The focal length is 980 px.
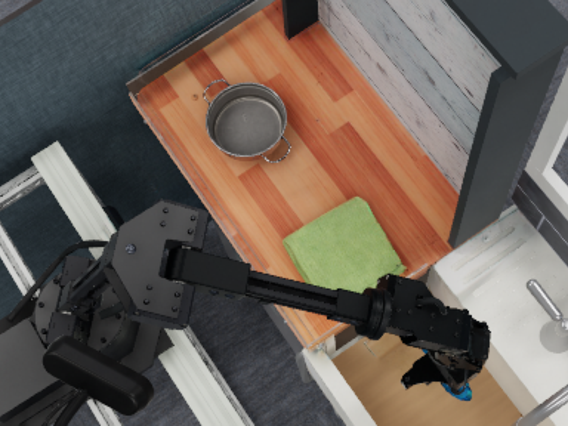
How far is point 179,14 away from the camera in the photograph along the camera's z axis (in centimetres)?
125.4

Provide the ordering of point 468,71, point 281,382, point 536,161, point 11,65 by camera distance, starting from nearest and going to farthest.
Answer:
point 468,71, point 536,161, point 11,65, point 281,382

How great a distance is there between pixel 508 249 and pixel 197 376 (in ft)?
1.28

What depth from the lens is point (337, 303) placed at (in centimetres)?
84.6

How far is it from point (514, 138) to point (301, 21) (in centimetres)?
41.3

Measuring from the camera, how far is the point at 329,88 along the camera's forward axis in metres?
1.23

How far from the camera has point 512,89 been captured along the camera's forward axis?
2.585 feet

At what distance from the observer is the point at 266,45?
1.26 m

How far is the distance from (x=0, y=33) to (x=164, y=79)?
0.24m

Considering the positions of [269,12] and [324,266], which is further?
[269,12]

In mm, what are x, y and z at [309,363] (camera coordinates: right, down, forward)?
(30, 174, 1139)

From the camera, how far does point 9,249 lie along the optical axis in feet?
3.88

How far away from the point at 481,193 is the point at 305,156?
0.27 metres

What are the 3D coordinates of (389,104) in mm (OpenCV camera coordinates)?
(129, -133, 1206)

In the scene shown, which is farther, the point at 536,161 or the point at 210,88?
the point at 210,88

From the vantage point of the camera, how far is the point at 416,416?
1.21 meters

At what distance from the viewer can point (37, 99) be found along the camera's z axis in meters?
1.22
